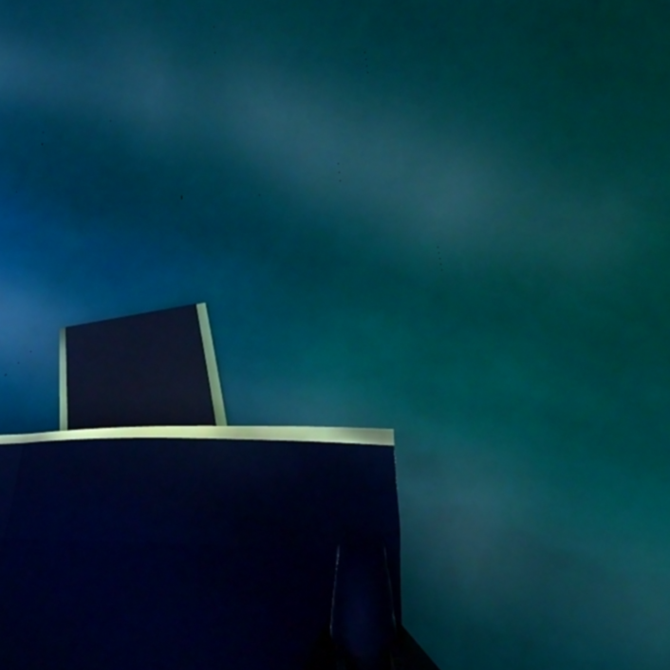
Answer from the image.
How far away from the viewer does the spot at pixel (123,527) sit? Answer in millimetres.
That's 109mm.
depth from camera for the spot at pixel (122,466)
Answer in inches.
Looks like 4.5in.
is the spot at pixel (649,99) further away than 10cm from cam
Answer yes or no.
Yes
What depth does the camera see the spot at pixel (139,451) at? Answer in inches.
I'd say 4.5in.
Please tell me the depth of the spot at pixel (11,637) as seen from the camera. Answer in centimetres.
The spot at pixel (11,637) sits about 11.2cm away.
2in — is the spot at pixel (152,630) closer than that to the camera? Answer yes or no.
No
